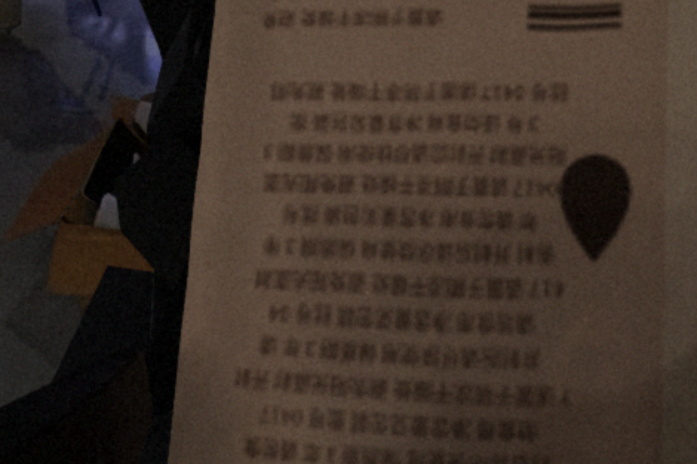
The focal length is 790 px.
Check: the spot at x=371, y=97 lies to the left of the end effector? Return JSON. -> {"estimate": true}
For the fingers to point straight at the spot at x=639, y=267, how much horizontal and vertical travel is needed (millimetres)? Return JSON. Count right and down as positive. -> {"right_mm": 28, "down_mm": -14}
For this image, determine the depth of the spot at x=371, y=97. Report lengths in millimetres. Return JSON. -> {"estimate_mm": 127}
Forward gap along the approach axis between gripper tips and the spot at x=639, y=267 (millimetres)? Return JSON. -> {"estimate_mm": 11}
